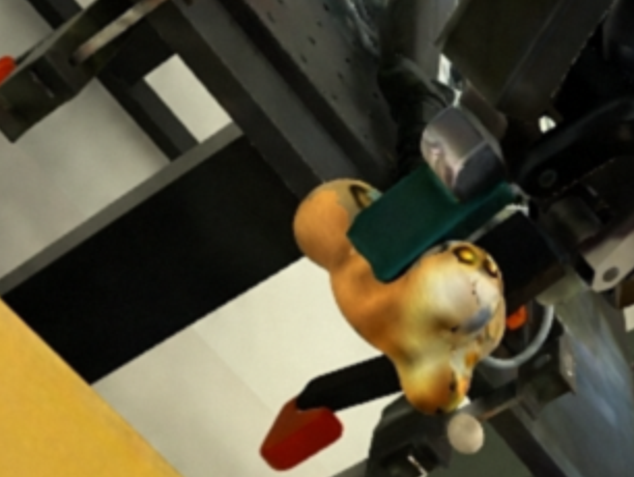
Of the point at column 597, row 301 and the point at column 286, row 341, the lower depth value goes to the point at column 597, row 301.
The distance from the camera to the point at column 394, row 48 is 59 centimeters.
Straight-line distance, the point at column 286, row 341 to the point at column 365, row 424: 22 centimeters.
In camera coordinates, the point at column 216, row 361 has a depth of 166 centimeters.
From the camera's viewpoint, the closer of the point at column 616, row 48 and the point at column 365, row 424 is the point at column 616, row 48.
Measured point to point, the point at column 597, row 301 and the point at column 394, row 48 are 32 centimeters apart.
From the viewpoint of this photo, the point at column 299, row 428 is 69 centimeters away.
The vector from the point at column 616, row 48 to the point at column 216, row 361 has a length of 145 centimeters.
